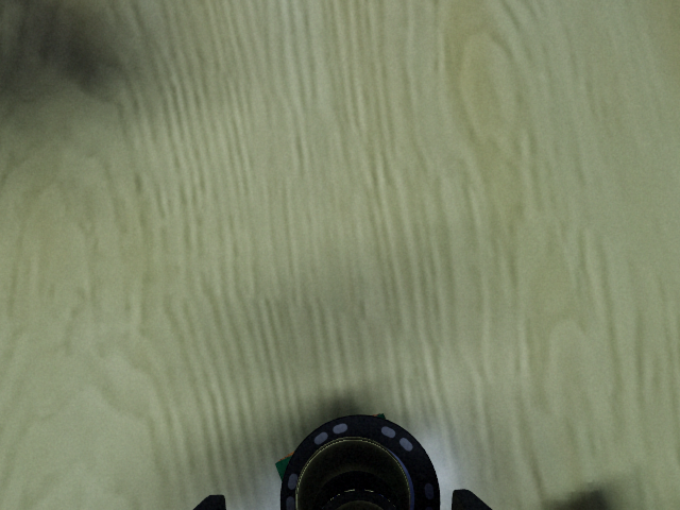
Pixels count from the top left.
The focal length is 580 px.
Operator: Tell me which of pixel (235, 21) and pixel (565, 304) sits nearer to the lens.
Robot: pixel (565, 304)
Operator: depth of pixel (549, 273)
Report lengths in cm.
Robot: 23.7 cm
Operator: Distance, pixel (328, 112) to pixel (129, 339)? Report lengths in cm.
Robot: 12.8 cm
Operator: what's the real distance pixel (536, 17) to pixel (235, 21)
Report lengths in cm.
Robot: 14.2 cm
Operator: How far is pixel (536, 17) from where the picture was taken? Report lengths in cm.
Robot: 27.2 cm
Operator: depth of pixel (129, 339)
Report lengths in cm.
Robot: 23.0 cm
